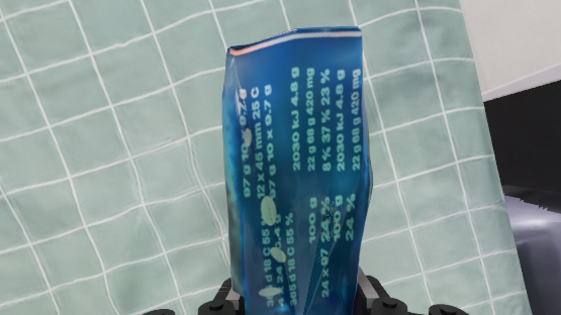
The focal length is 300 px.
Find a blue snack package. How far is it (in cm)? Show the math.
Location: (306, 137)
Edge pixels: (226, 201), (371, 192)
Span in pixels = sqrt((371 - 226)^2 + (201 - 192)^2) = 145 px
Real span ≈ 5.3 cm
Distance = focal length * real span / span in pixels = 300 * 5.3 / 145 = 11.0 cm
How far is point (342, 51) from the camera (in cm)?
9.9
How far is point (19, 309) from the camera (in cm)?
23.3
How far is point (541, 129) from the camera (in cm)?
39.1
